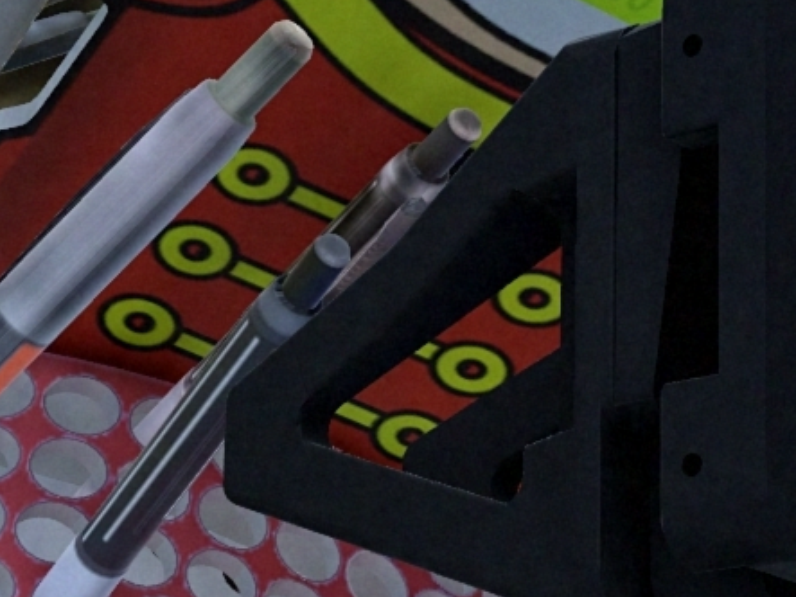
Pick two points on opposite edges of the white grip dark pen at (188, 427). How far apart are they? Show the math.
Physical span ≈ 1.0 cm
Endpoints: (169, 413), (219, 450)
Span in the image = √((219 − 169)² + (450 − 413)²) = 62 px
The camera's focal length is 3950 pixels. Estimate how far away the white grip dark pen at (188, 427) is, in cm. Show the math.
Depth = focal length × physical span / span in the image = 3950 × 1.0 / 62 = 63.7 cm
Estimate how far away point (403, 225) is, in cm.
65.4
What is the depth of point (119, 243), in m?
0.51
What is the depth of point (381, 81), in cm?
66.1
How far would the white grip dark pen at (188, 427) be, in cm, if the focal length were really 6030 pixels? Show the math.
Depth = focal length × physical span / span in the image = 6030 × 1.0 / 62 = 97.3 cm
